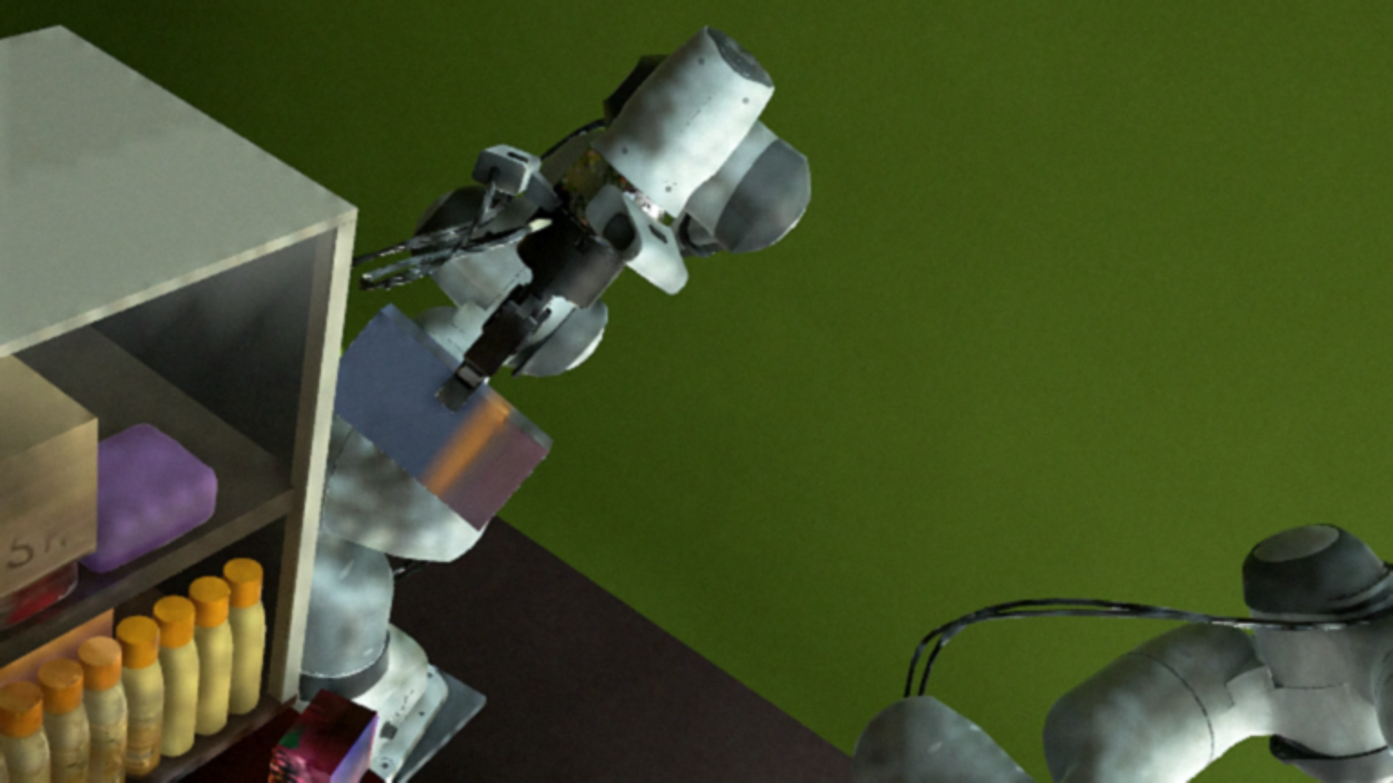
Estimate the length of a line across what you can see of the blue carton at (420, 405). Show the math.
Real size: about 17.0 cm
Endpoints: (349, 346), (517, 487)
Size in pixels = sqrt((517 - 349)^2 + (487 - 346)^2) = 219 px
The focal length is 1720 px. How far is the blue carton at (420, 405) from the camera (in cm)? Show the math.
Depth = focal length * real size / size in pixels = 1720 * 17.0 / 219 = 133.5 cm
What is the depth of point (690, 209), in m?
1.41
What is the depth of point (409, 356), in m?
1.33
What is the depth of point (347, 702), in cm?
126.5
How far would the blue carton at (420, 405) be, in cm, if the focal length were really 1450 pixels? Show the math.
Depth = focal length * real size / size in pixels = 1450 * 17.0 / 219 = 112.6 cm
